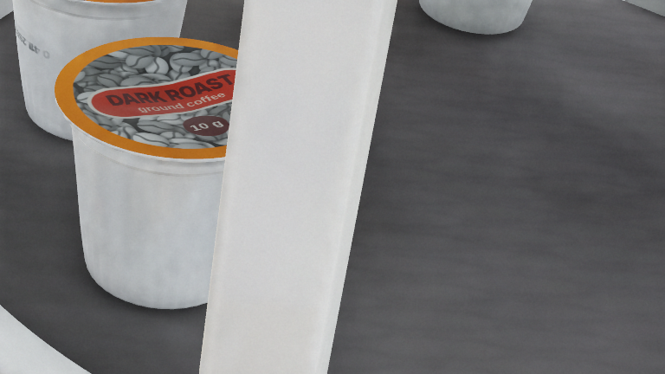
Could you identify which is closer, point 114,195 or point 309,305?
point 309,305

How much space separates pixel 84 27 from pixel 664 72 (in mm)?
194

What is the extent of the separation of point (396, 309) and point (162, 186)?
0.065 metres

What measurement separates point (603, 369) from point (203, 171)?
3.90 inches

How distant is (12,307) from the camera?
28.5 cm

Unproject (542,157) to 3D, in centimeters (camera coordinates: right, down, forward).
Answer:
(5.7, -0.8, 37.0)

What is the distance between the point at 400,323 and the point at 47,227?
0.274 feet

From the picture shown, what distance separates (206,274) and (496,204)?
0.091 metres

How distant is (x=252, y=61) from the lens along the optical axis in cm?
19.3

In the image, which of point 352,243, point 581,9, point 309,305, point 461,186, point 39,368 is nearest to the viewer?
point 309,305

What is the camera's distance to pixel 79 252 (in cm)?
30.5

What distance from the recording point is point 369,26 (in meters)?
0.184

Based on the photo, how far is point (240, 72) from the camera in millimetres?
194

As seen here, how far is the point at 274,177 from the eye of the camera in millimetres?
201

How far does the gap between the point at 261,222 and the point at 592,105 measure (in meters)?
0.215

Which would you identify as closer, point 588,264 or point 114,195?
point 114,195

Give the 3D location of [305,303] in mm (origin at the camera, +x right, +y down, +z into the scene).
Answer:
(-4, 18, 210)

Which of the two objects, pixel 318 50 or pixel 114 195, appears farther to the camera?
pixel 114 195

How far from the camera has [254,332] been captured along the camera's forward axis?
0.217m

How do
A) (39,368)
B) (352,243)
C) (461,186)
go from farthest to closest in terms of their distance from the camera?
(461,186), (352,243), (39,368)

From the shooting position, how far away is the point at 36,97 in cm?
33.9

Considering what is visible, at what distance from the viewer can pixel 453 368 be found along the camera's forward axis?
28.9 centimetres

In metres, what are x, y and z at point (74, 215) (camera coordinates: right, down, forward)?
(-0.060, 0.007, 0.316)
